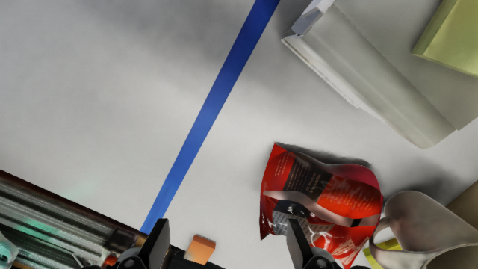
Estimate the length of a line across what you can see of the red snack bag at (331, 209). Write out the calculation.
True size ≈ 15.2 cm
Edges: (260, 186), (377, 225)
Apparent size = √((377 - 260)² + (225 - 186)²) = 123 px
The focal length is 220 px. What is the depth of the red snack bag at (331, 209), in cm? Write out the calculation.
Distance from the camera = focal length × true size / apparent size = 220 × 15.2 / 123 = 27.2 cm
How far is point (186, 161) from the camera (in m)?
0.33
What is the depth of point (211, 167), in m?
0.33
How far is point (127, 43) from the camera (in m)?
0.27
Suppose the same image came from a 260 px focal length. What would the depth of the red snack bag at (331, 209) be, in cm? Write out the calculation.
Distance from the camera = focal length × true size / apparent size = 260 × 15.2 / 123 = 32.1 cm
